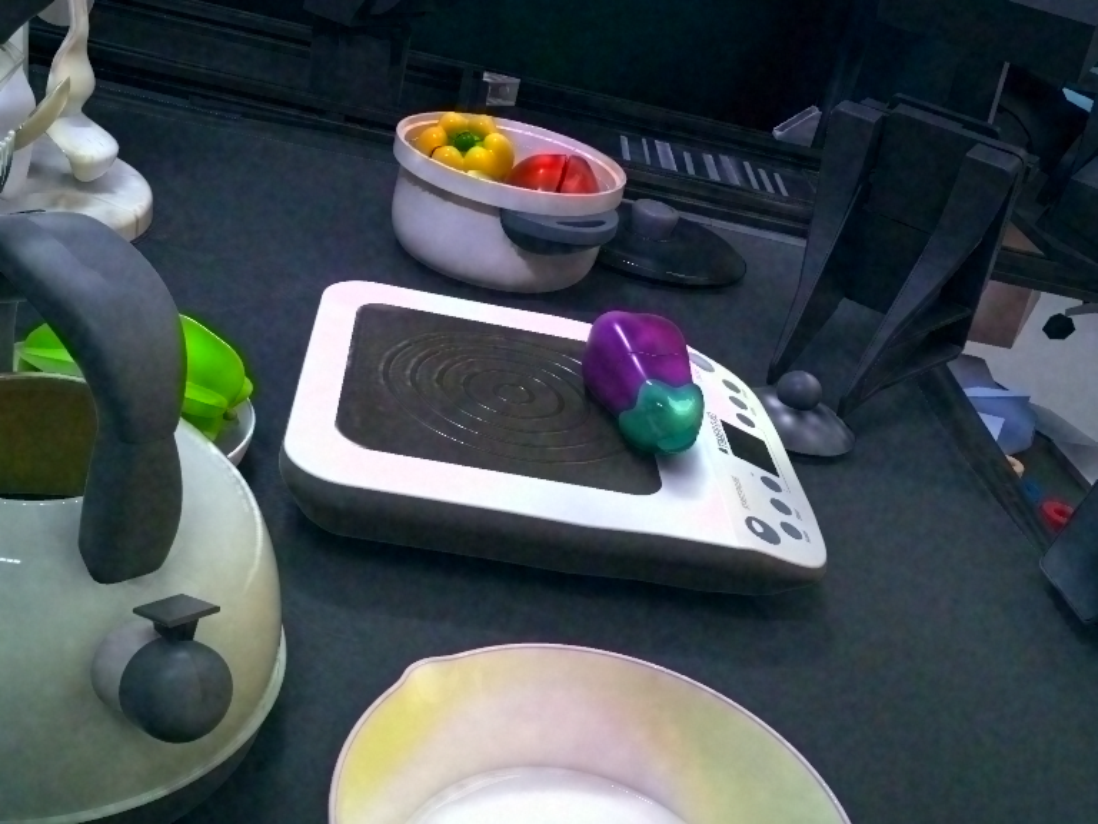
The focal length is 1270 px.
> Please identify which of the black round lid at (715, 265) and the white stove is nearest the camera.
the white stove
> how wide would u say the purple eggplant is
3.5 cm
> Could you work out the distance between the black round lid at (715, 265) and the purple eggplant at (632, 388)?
28.4 cm
